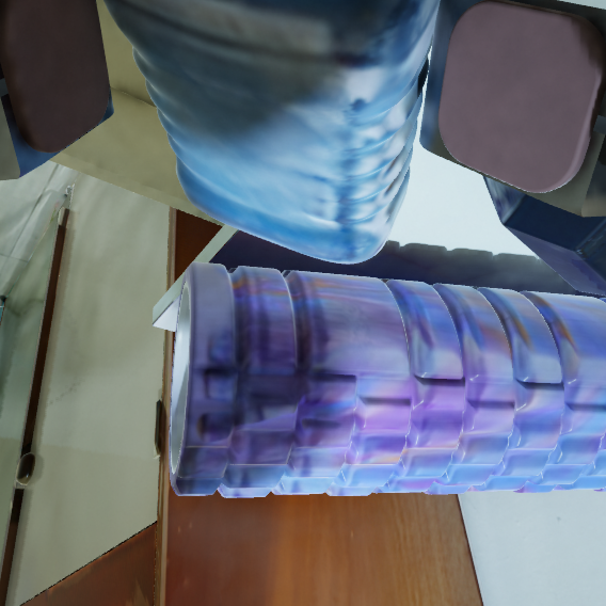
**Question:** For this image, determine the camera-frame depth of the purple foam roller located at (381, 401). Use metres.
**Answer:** 0.319 metres.

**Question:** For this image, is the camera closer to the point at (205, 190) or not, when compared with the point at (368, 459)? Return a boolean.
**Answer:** True

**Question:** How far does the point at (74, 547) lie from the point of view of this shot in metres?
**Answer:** 0.715 metres.

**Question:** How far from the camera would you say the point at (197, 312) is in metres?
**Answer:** 0.304 metres.

